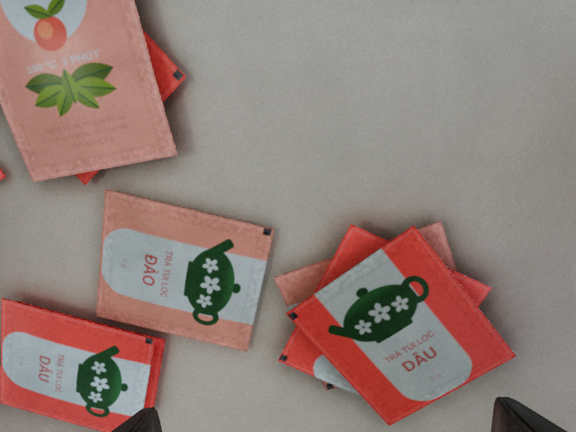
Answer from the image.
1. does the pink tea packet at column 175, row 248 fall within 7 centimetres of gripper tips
No.
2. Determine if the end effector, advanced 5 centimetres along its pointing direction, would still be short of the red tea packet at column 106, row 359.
Yes.
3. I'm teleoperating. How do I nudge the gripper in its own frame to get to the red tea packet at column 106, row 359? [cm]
Left by 9.8 centimetres, then down by 5.2 centimetres, then forward by 8.9 centimetres.
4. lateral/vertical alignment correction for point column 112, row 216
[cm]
Left by 8.8 centimetres, then up by 1.8 centimetres.
